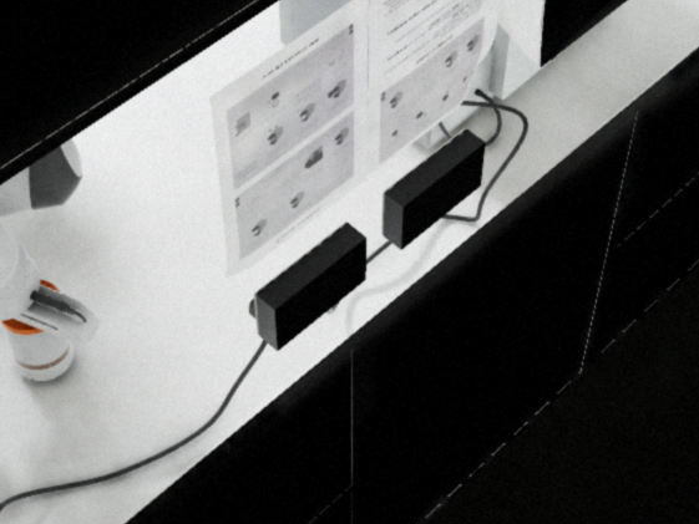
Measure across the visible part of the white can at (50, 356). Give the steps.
Physical size ≈ 7.5 cm
Edge pixels: (11, 353), (72, 358)
Apparent size = √((72 − 11)² + (358 − 353)²) = 61 px
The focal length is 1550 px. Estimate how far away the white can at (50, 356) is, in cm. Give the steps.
Depth = focal length × physical size / apparent size = 1550 × 7.5 / 61 = 190.6 cm
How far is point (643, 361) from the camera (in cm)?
307.7
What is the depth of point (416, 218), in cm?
185.9
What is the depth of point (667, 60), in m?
2.34
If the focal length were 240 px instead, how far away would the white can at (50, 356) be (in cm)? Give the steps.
Depth = focal length × physical size / apparent size = 240 × 7.5 / 61 = 29.5 cm
